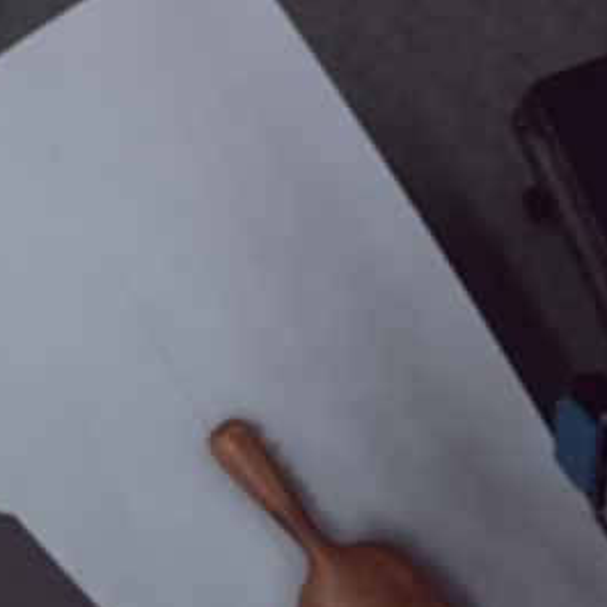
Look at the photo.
1. Estimate the camera's range to the spot at x=537, y=379. Measure in centimeters. Leave out the unit.
107.9
2. Estimate the camera's range to the spot at x=598, y=589. Measure in centimeters. Leave out the unit.
47.3
3. Estimate the camera's range to the spot at x=35, y=72. Measure in centimeters. Leave out the unit.
53.3
